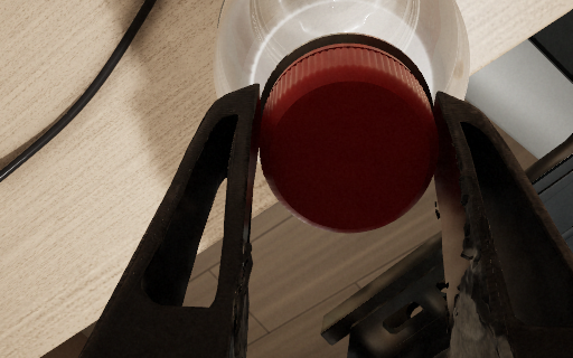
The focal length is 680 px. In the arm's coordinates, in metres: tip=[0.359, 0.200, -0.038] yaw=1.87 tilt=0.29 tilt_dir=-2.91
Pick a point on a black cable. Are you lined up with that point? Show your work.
Black cable: pixel (9, 170)
Spot straight below the gripper: (339, 67)
Error right in the picture ≈ -0.163 m
Error up in the picture ≈ -0.118 m
Picture right, in the arm's axes = (cos(yaw), sin(yaw)) = (cos(1.87), sin(1.87)) = (-0.295, 0.956)
Picture up, in the arm's axes = (-sin(yaw), cos(yaw)) = (-0.956, -0.295)
Move = error right × picture right + error up × picture up = -0.163 × (-0.295, 0.956) + (-0.118) × (-0.956, -0.295) = (0.161, -0.121) m
Goal = tip + move = (0.359, 0.200) + (0.161, -0.121) = (0.520, 0.079) m
Distance to move = √(0.161² + (-0.121)²) = 0.201 m
Lined up (within 0.02 m)? 0.201 ≥ 0.02, so no
